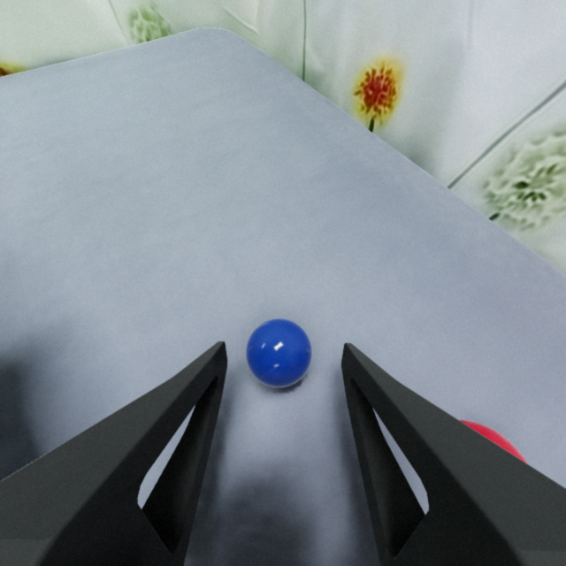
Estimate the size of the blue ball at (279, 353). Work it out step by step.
Physical span ≈ 3.2 cm
Edges: (279, 318), (279, 387)
Span in pixels = 387 − 318 = 69 px
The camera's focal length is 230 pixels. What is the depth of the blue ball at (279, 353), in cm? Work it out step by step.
Depth = focal length × physical span ÷ span in pixels = 230 × 3.2 ÷ 69 = 10.7 cm
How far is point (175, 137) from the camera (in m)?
0.224
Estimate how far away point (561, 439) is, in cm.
11.7
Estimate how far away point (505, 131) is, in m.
0.177
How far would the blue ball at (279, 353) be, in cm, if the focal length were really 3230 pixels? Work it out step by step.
Depth = focal length × physical span ÷ span in pixels = 3230 × 3.2 ÷ 69 = 149.8 cm
